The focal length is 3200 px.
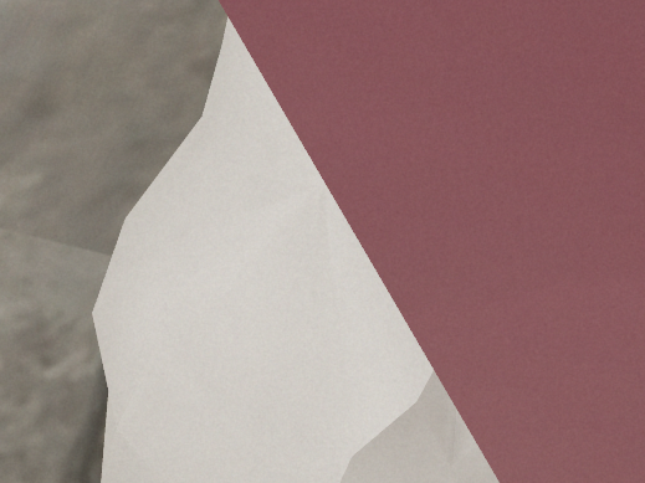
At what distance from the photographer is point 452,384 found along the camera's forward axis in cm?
64.4

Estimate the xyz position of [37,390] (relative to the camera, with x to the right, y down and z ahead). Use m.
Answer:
(-0.106, 0.055, 1.195)

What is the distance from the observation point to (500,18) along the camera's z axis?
17.62 inches

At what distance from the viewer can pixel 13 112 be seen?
4.068ft

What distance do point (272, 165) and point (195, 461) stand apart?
93 millimetres

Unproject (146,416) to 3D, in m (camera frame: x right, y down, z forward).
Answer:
(-0.054, 0.054, 0.984)

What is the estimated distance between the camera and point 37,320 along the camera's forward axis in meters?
1.205

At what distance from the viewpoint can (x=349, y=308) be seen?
95.5 cm

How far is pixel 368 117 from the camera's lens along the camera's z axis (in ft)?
1.666

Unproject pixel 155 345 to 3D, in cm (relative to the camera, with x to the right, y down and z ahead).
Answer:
(-5.0, 3.2, 97.2)

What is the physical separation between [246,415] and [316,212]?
0.065 m

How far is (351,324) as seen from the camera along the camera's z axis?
0.953 m

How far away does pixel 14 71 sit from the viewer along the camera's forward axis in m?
1.246

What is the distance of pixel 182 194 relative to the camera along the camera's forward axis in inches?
39.44
